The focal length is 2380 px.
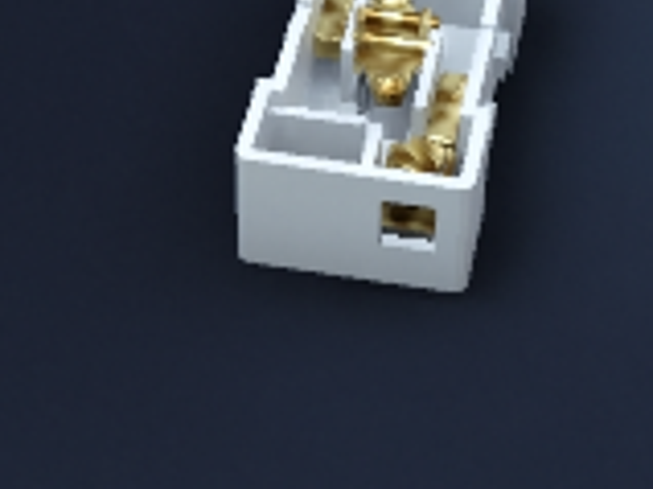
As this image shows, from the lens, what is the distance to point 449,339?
0.641 ft

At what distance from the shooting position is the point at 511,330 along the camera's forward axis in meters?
0.20

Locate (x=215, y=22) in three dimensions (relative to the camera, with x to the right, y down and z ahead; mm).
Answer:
(-10, -21, 223)

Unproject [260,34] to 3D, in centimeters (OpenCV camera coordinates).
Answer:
(-0.6, -2.0, 22.2)

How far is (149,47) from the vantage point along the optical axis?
0.22 m

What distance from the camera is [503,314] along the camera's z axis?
0.20m

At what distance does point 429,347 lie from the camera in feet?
0.64

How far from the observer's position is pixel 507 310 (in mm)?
198

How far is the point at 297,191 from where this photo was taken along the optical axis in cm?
19.3

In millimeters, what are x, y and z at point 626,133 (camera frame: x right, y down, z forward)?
(27, -10, 213)

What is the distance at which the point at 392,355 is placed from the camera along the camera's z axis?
0.637ft

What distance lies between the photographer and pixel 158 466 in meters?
0.19
